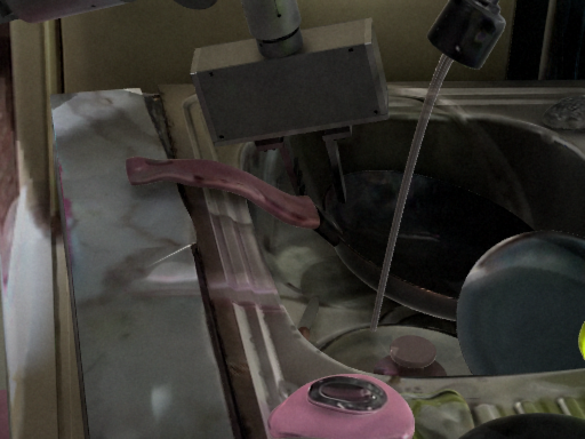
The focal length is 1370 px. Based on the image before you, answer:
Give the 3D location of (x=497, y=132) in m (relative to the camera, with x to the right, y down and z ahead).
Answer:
(0.215, -0.092, 1.431)

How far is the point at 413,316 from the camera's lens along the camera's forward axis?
1.326 metres

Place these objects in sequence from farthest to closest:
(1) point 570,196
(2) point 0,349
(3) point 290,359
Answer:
(2) point 0,349
(1) point 570,196
(3) point 290,359

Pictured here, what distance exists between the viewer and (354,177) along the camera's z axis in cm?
139.4

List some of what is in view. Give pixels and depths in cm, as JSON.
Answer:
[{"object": "tap spout", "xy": [461, 36], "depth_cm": 106.8}, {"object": "black frying pan", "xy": [369, 238], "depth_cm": 136.4}]

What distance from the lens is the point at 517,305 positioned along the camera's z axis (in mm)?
1236

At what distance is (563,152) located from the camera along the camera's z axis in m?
1.400

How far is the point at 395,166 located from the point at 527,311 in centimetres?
26.6

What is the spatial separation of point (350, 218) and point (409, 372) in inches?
9.32

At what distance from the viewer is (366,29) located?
1205mm

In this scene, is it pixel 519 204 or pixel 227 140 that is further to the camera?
pixel 519 204

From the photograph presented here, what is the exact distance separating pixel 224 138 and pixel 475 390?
1.206 ft

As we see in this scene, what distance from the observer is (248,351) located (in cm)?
103.8

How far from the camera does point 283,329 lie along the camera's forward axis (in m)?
1.079

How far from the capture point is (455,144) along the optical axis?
4.713ft

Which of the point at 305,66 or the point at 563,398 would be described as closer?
the point at 563,398

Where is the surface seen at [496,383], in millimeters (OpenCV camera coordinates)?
(154, 124, 1035)

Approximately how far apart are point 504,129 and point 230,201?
34.8 centimetres
